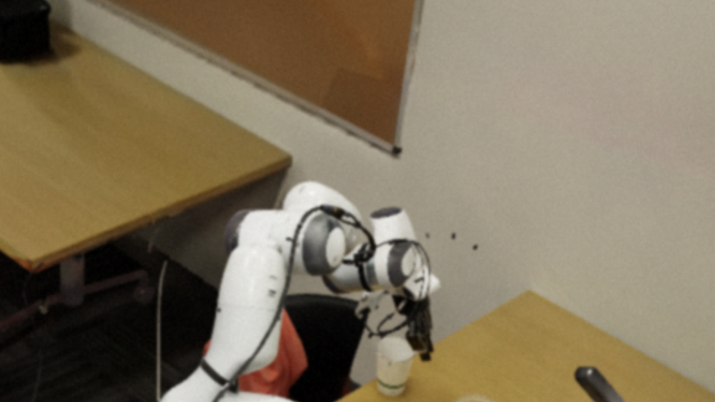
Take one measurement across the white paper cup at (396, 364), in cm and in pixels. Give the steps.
Actual size ≈ 12.6 cm
Edge pixels: (396, 337), (396, 394)
Size in the image = 394 - 337 = 57 px
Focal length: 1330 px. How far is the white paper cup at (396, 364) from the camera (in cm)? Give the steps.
Distance from the camera = focal length * actual size / size in the image = 1330 * 12.6 / 57 = 294.0 cm
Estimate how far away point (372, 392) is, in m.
2.980
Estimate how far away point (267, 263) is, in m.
2.189
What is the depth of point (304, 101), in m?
3.737
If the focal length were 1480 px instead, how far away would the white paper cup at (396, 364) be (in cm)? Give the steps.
Distance from the camera = focal length * actual size / size in the image = 1480 * 12.6 / 57 = 327.2 cm
